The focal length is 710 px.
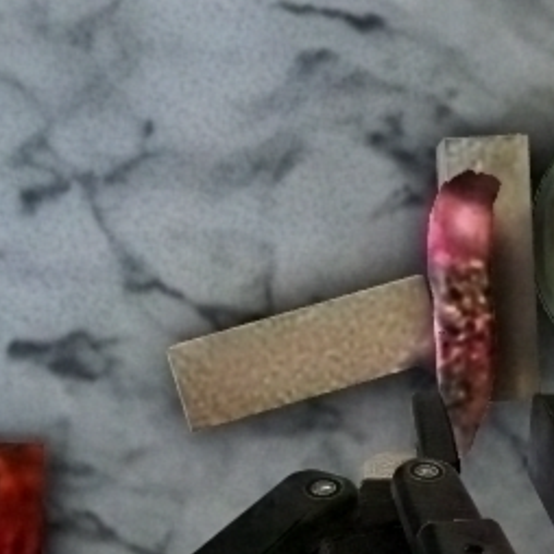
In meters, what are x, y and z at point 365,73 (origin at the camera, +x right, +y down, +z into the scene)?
(0.027, -0.061, 0.211)

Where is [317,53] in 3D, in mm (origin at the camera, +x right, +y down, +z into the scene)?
(13, -66, 212)

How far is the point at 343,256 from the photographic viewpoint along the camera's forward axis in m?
0.212

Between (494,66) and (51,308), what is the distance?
151 mm

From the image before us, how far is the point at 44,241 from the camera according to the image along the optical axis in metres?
0.220

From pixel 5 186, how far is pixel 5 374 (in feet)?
0.181

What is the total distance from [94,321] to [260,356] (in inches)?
2.10

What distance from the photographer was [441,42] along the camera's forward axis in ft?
0.685

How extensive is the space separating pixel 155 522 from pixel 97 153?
0.366ft

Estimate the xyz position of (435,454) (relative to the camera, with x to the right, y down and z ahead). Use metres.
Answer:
(0.030, 0.034, 0.132)

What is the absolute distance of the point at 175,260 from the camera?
0.217 meters

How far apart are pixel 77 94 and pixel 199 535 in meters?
0.136

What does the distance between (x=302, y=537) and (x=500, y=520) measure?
0.127 m

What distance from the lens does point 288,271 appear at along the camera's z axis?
0.214 m

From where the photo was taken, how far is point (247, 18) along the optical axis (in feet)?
0.701

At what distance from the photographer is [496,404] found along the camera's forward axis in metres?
0.209

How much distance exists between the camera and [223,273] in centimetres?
21.5

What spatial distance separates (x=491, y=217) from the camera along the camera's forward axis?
192mm
